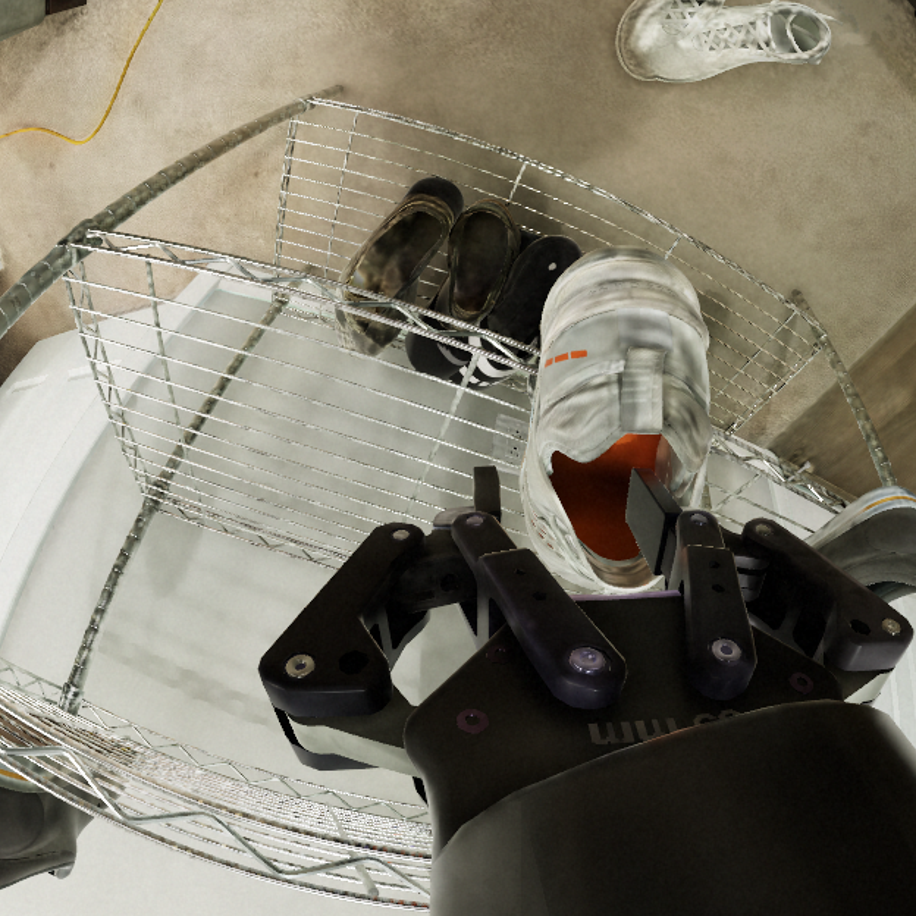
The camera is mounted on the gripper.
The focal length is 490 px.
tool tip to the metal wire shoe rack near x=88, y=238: 14.8 inches
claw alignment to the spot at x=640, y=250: right: 1.9 inches, up: 3.5 inches
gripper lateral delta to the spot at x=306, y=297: left: 5.2 inches
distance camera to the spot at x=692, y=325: 7.4 inches
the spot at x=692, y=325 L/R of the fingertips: right
